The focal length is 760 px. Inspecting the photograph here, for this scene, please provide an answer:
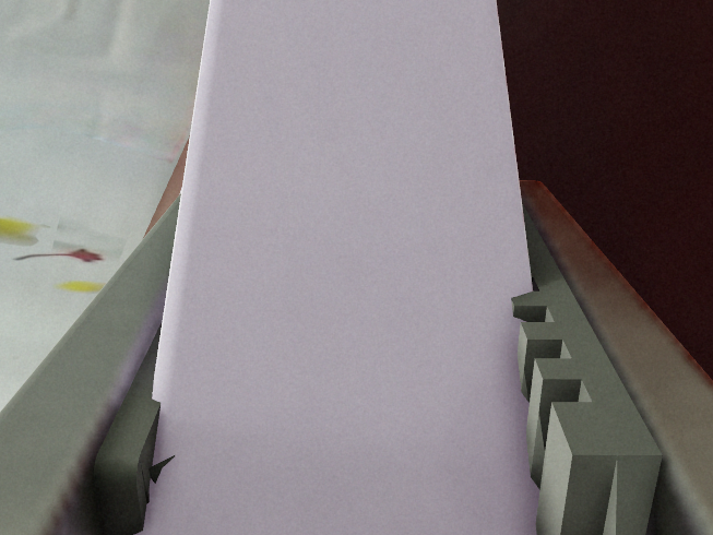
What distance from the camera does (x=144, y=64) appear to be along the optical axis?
0.46 metres

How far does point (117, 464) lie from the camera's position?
0.03 m

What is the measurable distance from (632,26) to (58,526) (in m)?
0.14

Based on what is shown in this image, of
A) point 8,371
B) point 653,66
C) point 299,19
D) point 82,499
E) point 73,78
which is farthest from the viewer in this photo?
point 8,371

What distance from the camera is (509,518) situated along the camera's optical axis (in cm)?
4.0

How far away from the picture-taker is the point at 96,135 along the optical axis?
527 millimetres

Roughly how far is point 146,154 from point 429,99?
52.3 centimetres

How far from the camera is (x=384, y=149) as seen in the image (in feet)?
0.16

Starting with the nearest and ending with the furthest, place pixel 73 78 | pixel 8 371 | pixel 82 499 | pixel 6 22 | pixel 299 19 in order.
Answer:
pixel 82 499 < pixel 299 19 < pixel 6 22 < pixel 73 78 < pixel 8 371

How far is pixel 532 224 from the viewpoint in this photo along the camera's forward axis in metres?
0.06

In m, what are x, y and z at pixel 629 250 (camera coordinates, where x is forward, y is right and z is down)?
(0.131, 0.047, -0.003)

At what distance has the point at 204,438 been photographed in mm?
38

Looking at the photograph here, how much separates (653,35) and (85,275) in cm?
64.2

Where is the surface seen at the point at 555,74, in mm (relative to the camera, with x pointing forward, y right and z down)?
(157, 42, -40)

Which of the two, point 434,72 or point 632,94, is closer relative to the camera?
point 434,72

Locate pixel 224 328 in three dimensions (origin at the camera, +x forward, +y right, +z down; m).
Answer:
(0.041, -0.007, 0.003)

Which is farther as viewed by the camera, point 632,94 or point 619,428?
point 632,94

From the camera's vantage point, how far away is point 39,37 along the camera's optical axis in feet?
1.43

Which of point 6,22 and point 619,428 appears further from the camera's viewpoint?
point 6,22

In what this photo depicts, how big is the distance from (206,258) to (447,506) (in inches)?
0.73

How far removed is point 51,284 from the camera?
707mm

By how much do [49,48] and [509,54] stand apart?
353 millimetres
